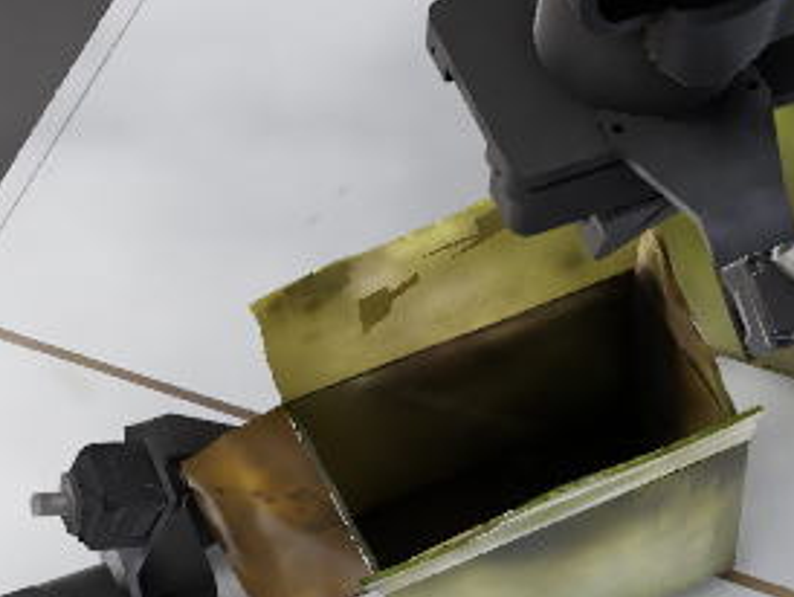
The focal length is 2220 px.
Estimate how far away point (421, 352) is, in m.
0.75
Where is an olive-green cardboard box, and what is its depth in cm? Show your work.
Position in the image: (476, 369)
Edge pixels: (223, 551), (706, 338)
Apparent size = √((706 − 223)² + (551 − 338)²) = 528 px
Real size ≈ 17.2 cm
Distance from the camera = focal length × real size / apparent size = 2220 × 17.2 / 528 = 72.3 cm
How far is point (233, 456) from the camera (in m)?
0.74
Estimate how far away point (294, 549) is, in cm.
72.2
